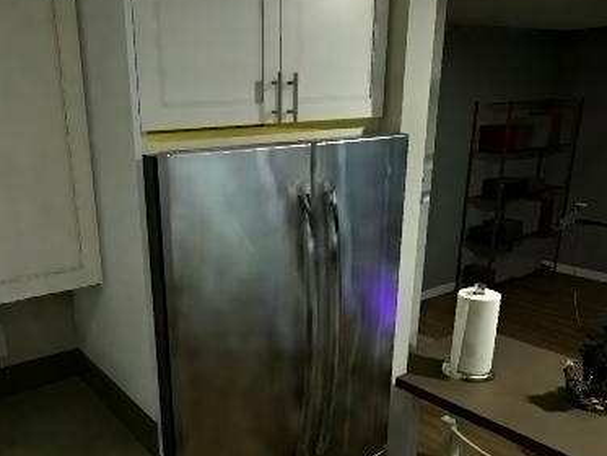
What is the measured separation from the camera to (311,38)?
1.688 m

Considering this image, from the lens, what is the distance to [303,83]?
169.6cm

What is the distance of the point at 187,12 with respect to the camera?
1419 millimetres

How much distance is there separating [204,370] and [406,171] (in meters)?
0.881

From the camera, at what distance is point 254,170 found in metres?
1.453

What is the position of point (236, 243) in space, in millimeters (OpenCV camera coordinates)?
(-175, 41, 1457)

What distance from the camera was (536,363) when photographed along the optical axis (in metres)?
2.261

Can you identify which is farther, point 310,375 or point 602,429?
point 602,429

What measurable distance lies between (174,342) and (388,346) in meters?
0.819

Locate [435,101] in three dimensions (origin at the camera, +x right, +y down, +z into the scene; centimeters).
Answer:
(63.6, -61.7, 306.7)

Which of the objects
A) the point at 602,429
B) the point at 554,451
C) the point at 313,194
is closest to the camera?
the point at 313,194

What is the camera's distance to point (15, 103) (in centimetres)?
143.2

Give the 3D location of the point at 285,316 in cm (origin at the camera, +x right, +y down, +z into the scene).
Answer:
(-5.4, 25.2, 160.1)

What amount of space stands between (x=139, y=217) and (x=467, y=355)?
1298mm

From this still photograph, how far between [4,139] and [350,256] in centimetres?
101.8

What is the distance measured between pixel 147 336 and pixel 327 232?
584 millimetres

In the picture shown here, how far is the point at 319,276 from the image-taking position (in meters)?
1.659

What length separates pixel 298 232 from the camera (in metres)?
1.577

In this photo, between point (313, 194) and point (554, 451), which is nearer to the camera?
point (313, 194)

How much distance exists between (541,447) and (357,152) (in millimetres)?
1017

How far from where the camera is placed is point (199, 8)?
1.438 metres

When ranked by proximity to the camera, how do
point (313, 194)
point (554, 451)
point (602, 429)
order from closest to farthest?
1. point (313, 194)
2. point (554, 451)
3. point (602, 429)
